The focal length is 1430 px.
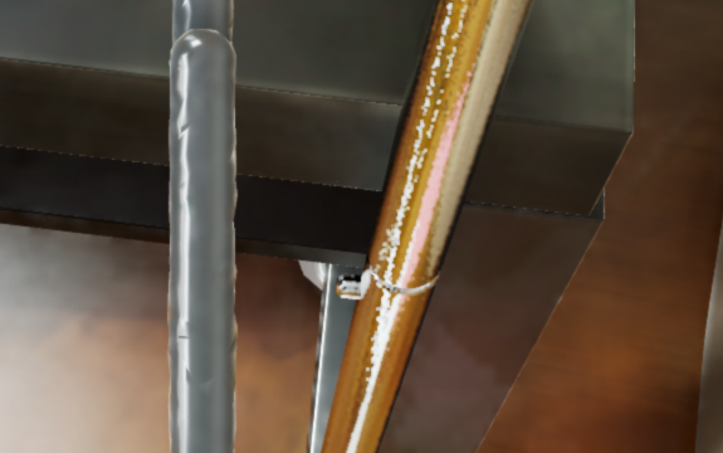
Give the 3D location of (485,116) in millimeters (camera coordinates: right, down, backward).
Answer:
(30, -27, -362)

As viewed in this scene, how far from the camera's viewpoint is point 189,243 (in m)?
0.145

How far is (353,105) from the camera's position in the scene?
16.12 inches

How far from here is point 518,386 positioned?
2.836ft

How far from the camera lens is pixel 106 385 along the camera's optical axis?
837mm

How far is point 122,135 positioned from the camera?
43.4 cm

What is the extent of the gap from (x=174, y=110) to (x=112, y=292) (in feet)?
2.402

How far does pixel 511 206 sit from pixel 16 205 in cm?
27.3

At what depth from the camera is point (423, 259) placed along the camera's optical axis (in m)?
0.427

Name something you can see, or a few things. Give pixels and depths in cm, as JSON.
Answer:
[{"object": "black hanger", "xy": [204, 430], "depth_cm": 14.4}]

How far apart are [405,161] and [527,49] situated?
0.061 meters

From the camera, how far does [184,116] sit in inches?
5.74

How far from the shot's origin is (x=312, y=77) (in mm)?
410

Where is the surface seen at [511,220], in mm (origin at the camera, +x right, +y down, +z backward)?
(47, -2, -460)
